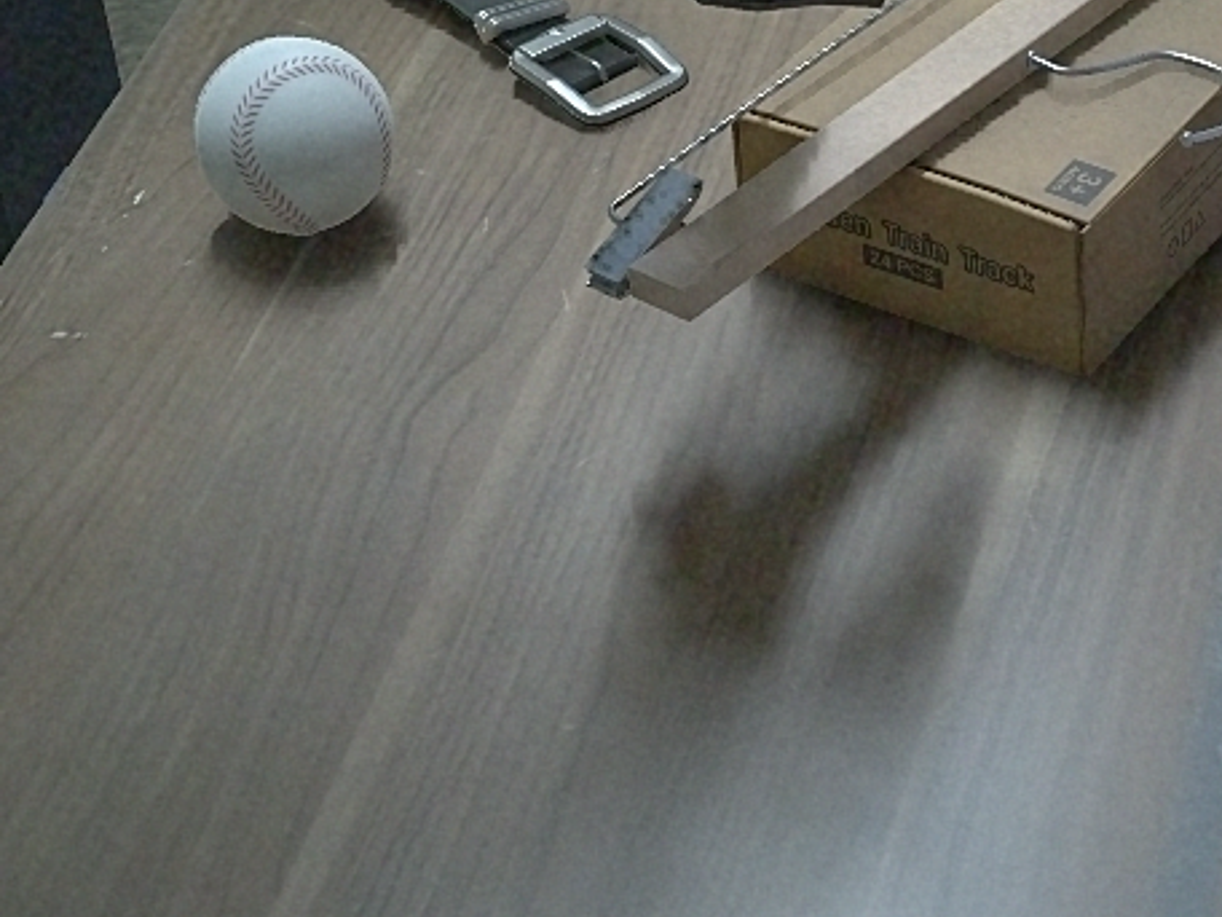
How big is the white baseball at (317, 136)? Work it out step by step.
Real size ~ 7.0 cm
Edge pixels: (196, 136), (393, 136)
Size in the image = 393 - 196 = 197 px
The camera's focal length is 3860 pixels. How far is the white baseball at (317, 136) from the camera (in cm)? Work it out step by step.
Distance = focal length * real size / size in the image = 3860 * 7.0 / 197 = 137.2 cm
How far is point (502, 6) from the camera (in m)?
1.50
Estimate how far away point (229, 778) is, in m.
1.18
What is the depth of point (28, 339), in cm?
136.6
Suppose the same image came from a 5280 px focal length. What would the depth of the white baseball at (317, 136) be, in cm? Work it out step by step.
Distance = focal length * real size / size in the image = 5280 * 7.0 / 197 = 187.6 cm
